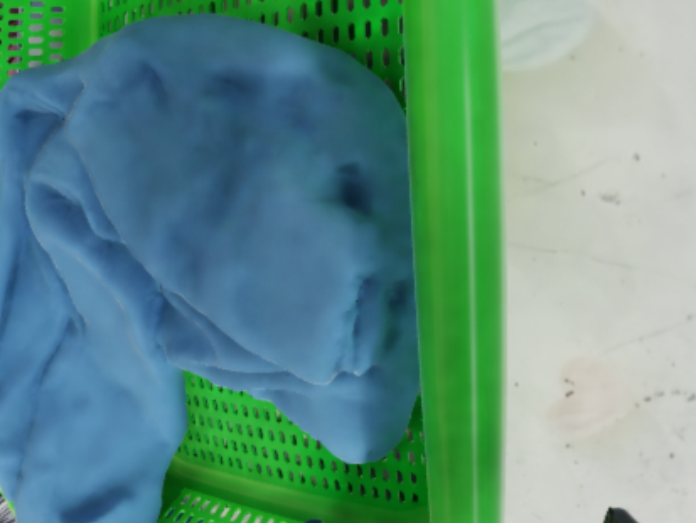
What's the distance to the spot at pixel 558,83 from the camera position?
A: 1.42 m
B: 0.69 m
C: 0.16 m
D: 0.34 m
-> C: 0.16 m
Depth to the spot at pixel 619,459, please.
A: 0.11 m
B: 0.18 m
-> B: 0.18 m
Along the viewing direction, how far away is the spot at pixel 48,373?
A: 0.12 m
B: 0.24 m
-> B: 0.24 m
Find the distance between the spot at pixel 273,444 and the camera.
A: 0.25 m
B: 1.29 m
C: 0.44 m
D: 0.75 m
-> A: 0.25 m
From the camera's viewpoint, is the spot at pixel 235,429 closer in than the spot at pixel 639,392?
A: Yes
B: No
-> B: No
